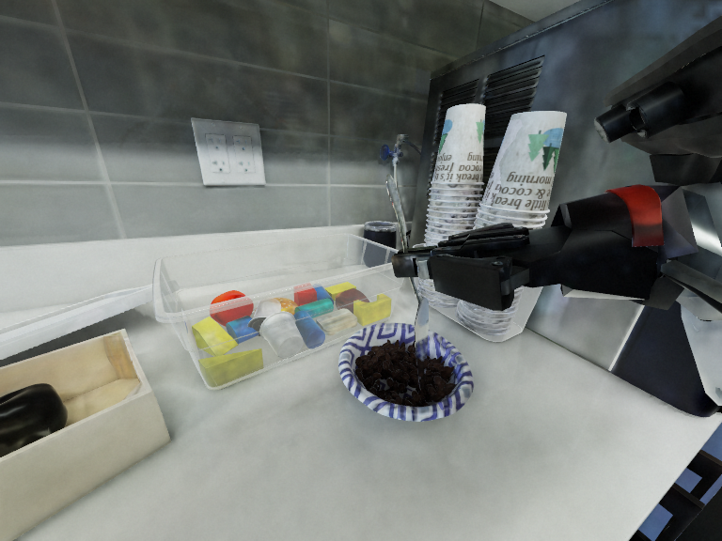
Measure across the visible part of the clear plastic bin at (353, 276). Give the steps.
Real span ≈ 29.0 cm
Edges: (172, 325), (397, 294)
Span in the image = √((397 − 172)² + (325 − 294)²) = 227 px
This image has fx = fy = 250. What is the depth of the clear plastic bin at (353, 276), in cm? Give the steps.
Depth = focal length × real span / span in the image = 250 × 29.0 / 227 = 31.9 cm
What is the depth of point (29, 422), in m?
0.205
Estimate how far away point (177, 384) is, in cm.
29.6
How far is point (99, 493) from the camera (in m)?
0.196
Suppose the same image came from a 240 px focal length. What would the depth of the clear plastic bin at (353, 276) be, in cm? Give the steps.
Depth = focal length × real span / span in the image = 240 × 29.0 / 227 = 30.7 cm
